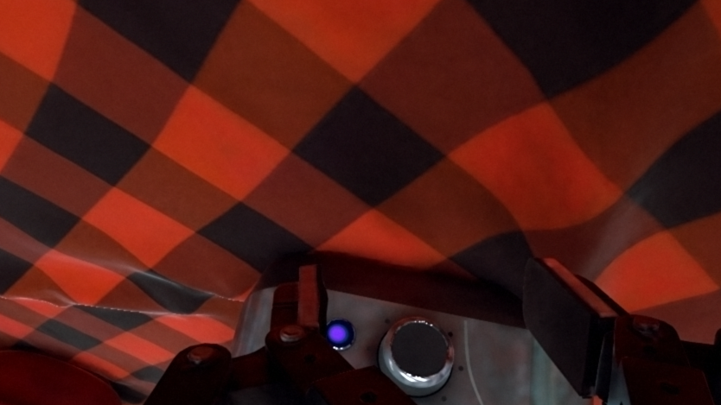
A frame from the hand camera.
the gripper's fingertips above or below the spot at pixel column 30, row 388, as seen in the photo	above
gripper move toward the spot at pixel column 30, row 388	left by 9.4 inches / down by 7.1 inches / forward by 8.0 inches
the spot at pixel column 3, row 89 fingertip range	6.5 inches
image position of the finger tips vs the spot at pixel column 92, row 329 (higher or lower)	higher
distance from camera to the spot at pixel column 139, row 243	10.7 inches
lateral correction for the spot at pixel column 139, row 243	left
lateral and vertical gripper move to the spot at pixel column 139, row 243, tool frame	left by 4.5 inches / down by 1.0 inches
